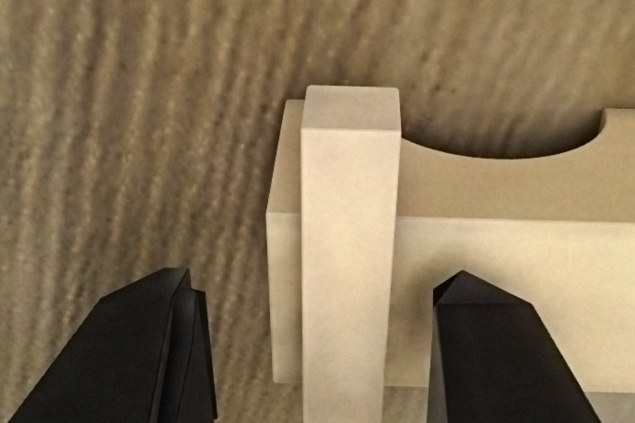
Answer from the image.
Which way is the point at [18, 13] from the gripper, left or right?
Left.
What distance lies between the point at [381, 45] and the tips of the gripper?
42mm.
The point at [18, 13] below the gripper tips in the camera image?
No.
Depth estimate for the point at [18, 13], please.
119mm.
